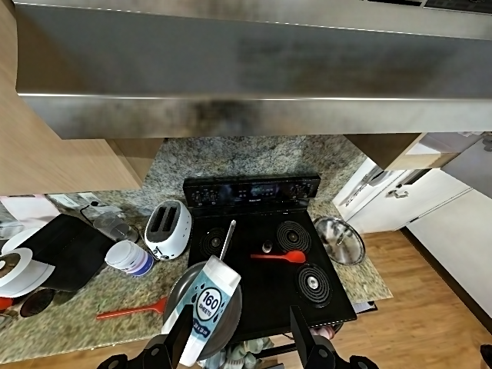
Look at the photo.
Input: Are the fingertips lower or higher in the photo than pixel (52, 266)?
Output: lower
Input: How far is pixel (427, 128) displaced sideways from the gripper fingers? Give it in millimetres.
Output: right by 237 millimetres
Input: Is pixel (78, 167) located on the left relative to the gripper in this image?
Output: yep
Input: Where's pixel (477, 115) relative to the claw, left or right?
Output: right
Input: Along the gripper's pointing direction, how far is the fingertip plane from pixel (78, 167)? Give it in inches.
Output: 6 inches
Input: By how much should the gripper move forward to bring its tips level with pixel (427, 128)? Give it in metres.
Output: 0.02 metres
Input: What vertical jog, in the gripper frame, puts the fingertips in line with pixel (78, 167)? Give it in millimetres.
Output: up by 174 millimetres
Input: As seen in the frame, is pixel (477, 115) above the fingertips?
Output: yep
